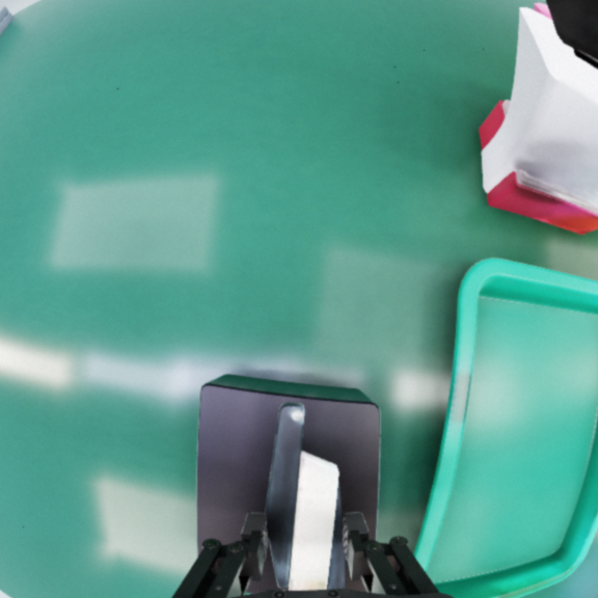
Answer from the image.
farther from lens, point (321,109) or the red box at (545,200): point (321,109)
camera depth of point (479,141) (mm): 222
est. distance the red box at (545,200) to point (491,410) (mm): 158
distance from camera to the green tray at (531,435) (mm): 190
